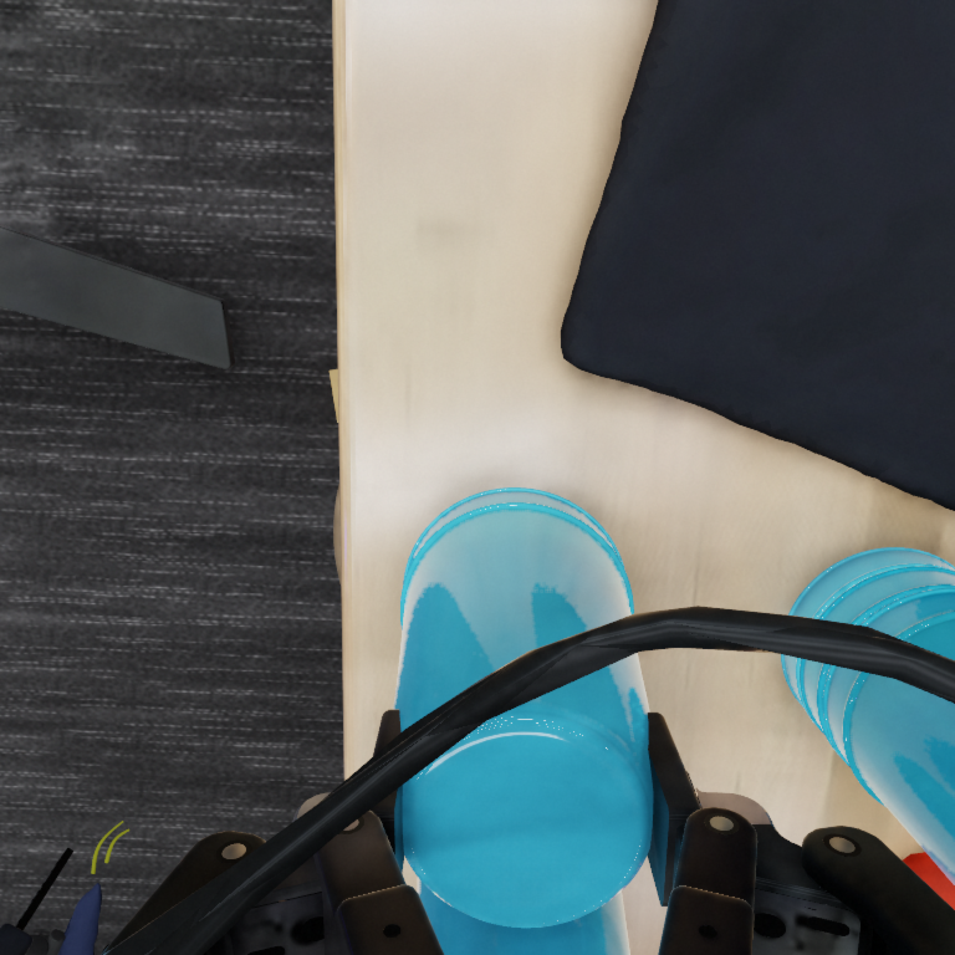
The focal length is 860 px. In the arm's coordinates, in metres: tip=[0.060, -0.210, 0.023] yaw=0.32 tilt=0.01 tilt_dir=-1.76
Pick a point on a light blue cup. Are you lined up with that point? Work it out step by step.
Light blue cup: pixel (847, 567)
Where the gripper would land: (507, 568)
Offset right in the picture ≈ 0.118 m
Offset up in the picture ≈ 0.002 m
Picture right, in the arm's axes = (cos(yaw), sin(yaw)) = (cos(0.32), sin(0.32)) = (0.949, 0.315)
Picture up, in the arm's axes = (-sin(yaw), cos(yaw)) = (-0.315, 0.949)
Move = offset right × picture right + offset up × picture up = 0.118 × (0.949, 0.315) + 0.002 × (-0.315, 0.949) = (0.111, 0.039) m
Target = tip + move = (0.060, -0.210) + (0.111, 0.039) = (0.171, -0.171) m
Distance to move = √(0.111² + 0.039²) = 0.118 m
Lined up (within 0.02 m)? 0.118 ≥ 0.02, so no
